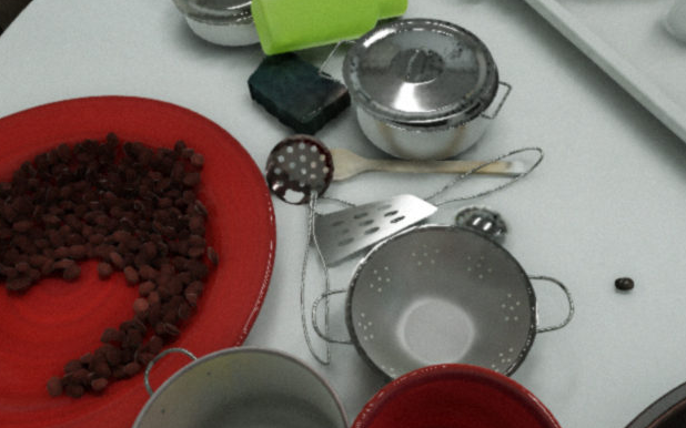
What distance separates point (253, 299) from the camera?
35.3cm
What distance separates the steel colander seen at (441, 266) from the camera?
36.3cm
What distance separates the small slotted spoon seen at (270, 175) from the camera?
42.3cm
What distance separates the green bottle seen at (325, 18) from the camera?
46.5cm
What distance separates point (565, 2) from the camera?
50.1cm
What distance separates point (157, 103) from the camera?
44.2cm
